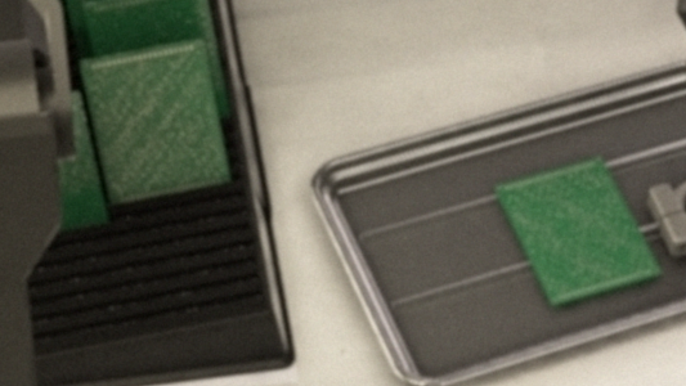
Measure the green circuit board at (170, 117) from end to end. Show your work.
Actual size ≈ 6.0 cm
Opposite edges: (95, 133), (215, 109)
Size in the image = sqrt((215 - 95)^2 + (133 - 109)^2) = 122 px
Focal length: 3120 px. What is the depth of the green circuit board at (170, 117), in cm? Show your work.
Depth = focal length * actual size / size in the image = 3120 * 6.0 / 122 = 153.4 cm
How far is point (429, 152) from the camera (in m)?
1.608
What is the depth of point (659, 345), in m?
1.551
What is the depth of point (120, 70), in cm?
152.4
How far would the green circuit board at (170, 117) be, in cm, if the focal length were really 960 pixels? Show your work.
Depth = focal length * actual size / size in the image = 960 * 6.0 / 122 = 47.2 cm
